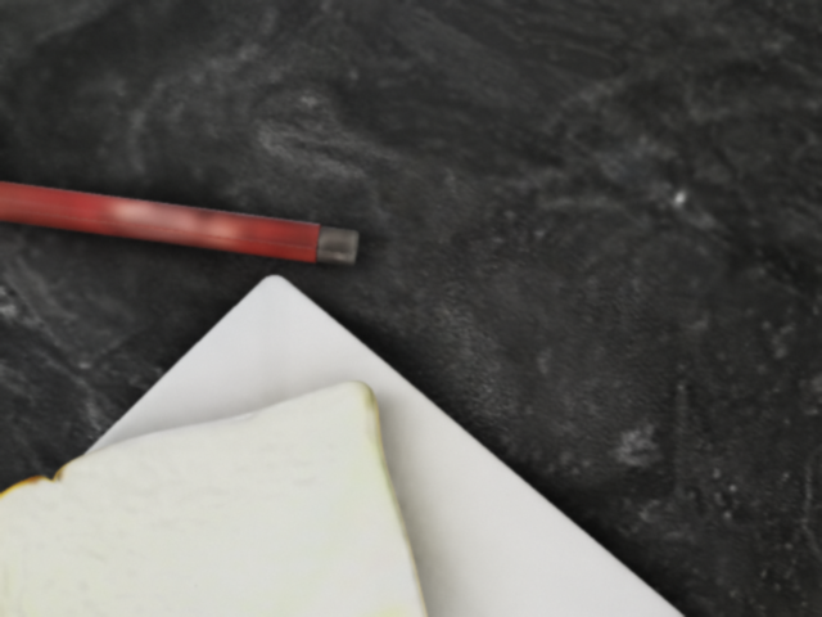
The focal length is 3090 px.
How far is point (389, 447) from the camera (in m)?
0.965
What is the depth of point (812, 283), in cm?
100.6
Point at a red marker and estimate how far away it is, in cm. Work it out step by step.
Pixel: (68, 207)
Endpoints: (175, 243), (180, 205)
Apparent size = sqrt((180 - 175)^2 + (243 - 205)^2) = 38 px
Actual size: about 1.2 cm
Distance = focal length * actual size / apparent size = 3090 * 1.2 / 38 = 97.6 cm
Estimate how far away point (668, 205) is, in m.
1.017
